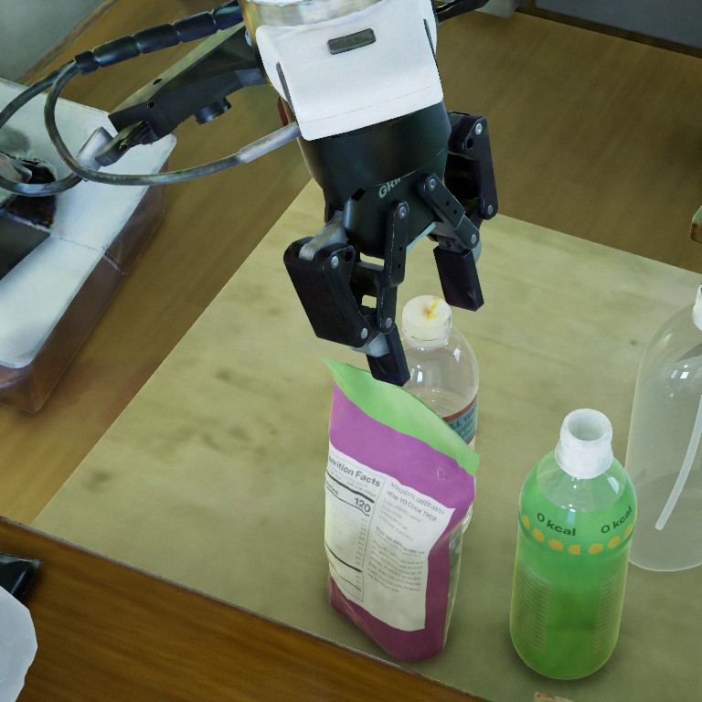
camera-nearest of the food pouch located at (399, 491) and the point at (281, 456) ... the food pouch located at (399, 491)
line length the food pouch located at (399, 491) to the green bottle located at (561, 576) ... 10.4 cm
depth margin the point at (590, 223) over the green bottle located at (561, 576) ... 172.9 cm
